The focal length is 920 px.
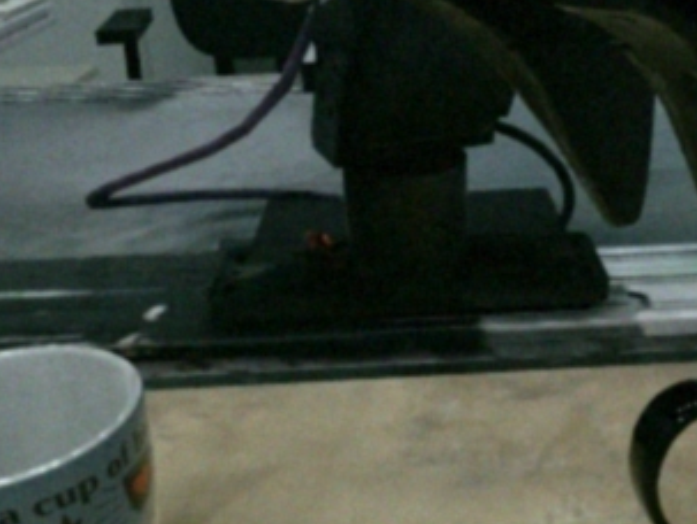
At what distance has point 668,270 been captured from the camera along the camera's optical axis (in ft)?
1.599

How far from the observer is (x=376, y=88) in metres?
0.386

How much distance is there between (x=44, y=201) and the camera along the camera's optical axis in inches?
26.60

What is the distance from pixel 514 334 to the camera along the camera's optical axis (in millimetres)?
447

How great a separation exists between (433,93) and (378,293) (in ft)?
0.352

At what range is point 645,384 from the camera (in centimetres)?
39.1

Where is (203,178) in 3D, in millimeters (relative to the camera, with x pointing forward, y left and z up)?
(700, 106, 62)

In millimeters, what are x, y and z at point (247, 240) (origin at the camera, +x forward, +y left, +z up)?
(565, 60, 13)

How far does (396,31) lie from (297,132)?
41.8cm

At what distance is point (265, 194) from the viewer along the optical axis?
60.3 centimetres

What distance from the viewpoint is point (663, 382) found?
39.1 cm

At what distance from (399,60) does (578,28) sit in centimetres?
13.8

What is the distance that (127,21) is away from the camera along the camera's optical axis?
1.811 meters

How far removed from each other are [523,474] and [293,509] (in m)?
0.086

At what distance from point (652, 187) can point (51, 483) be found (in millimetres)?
496

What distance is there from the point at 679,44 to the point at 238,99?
0.759 meters

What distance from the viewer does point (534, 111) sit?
0.867 ft

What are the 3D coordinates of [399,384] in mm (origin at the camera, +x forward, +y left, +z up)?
(408, -23, -55)
